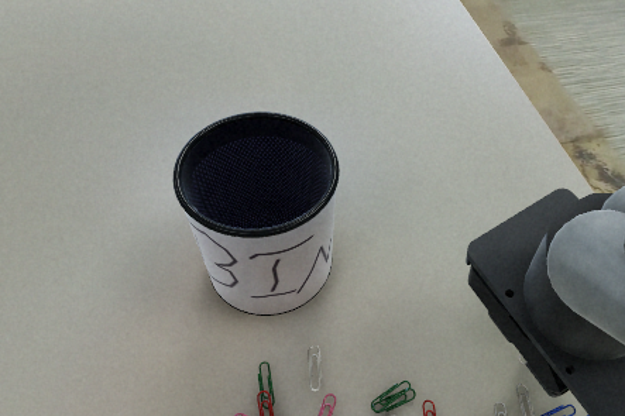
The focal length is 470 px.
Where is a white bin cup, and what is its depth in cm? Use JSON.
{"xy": [239, 193], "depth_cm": 32.0}
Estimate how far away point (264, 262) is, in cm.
24.9
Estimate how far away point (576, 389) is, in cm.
19.7
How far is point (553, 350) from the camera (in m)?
0.206
